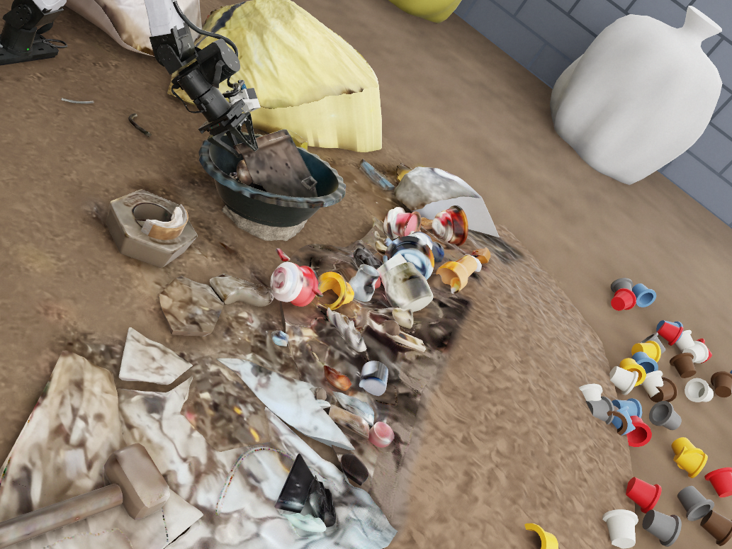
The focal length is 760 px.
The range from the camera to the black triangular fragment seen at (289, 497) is 1.13 m.
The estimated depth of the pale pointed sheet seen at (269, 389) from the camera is 1.31 m.
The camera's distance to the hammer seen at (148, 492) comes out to 0.99 m.
